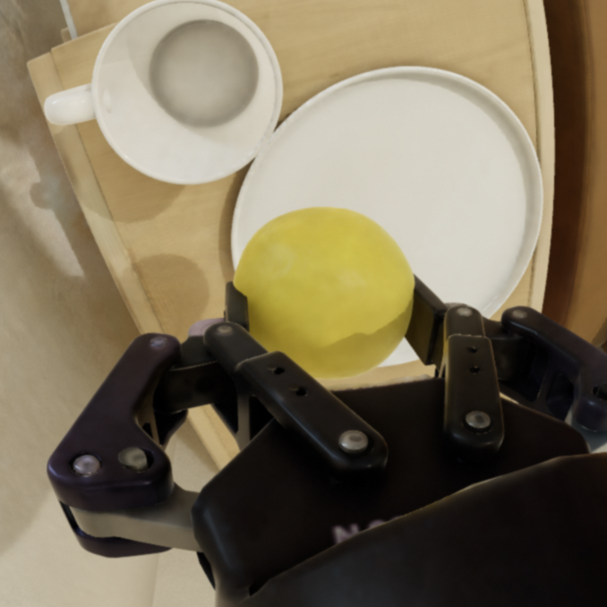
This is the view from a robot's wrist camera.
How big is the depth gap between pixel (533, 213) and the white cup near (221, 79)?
0.090 m
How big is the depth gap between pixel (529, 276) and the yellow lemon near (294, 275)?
0.258 m
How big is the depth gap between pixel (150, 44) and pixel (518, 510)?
0.174 m
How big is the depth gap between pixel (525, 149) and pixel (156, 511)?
0.231 m
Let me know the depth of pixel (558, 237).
0.472 m
